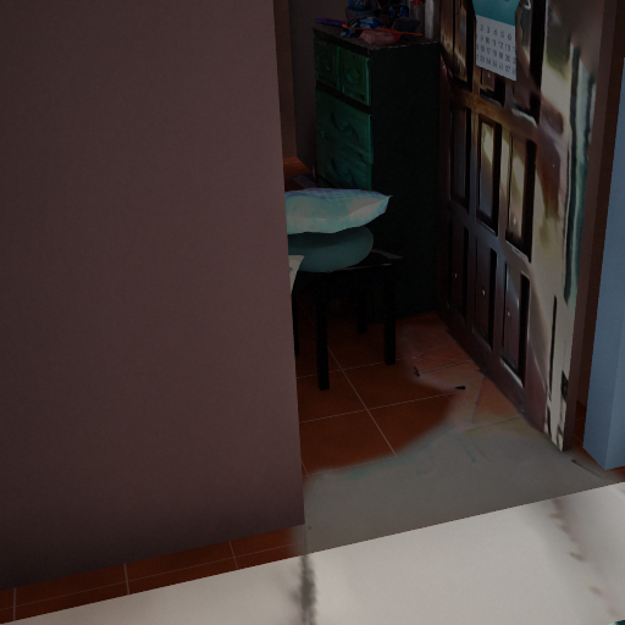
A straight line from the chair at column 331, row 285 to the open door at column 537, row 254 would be 0.75 m long.
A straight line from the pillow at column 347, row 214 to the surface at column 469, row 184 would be 0.48 m long.
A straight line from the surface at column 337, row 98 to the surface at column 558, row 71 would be 1.30 m long.
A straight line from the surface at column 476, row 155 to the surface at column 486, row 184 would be 0.12 m long.
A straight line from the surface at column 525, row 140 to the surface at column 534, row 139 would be 0.06 m long.
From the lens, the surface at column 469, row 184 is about 3.25 m away.
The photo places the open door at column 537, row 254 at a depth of 2.83 m.
